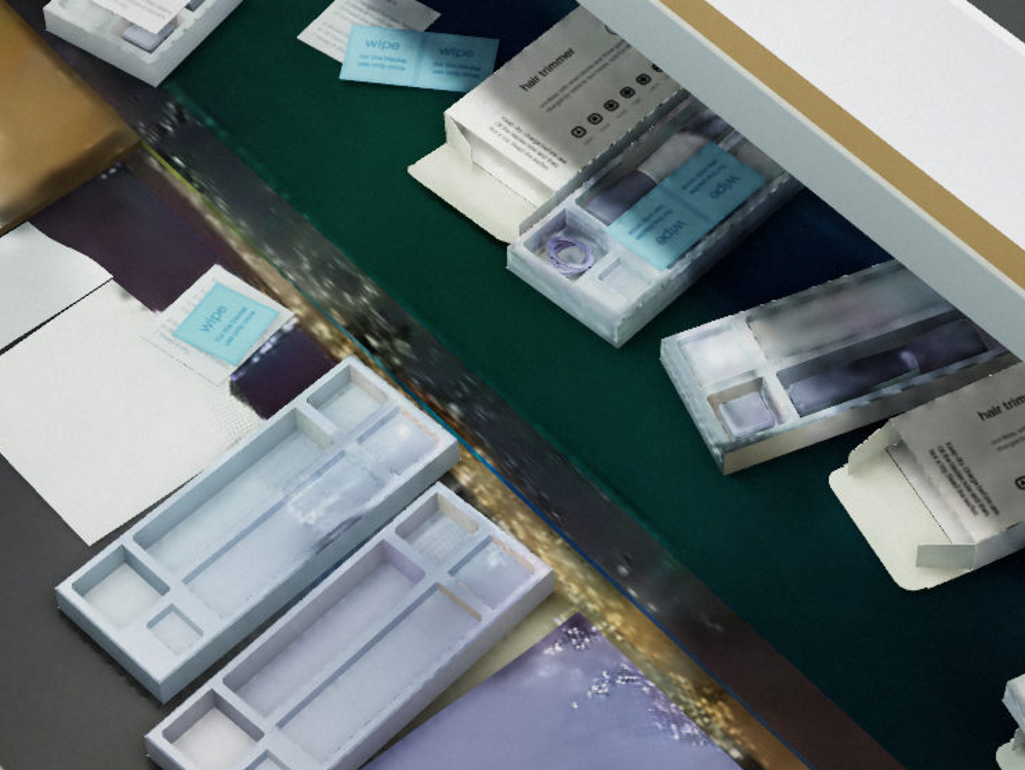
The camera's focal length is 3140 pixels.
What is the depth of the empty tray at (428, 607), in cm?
197.2
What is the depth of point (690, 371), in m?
2.001
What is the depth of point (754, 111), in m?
1.571
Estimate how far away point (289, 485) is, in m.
1.971
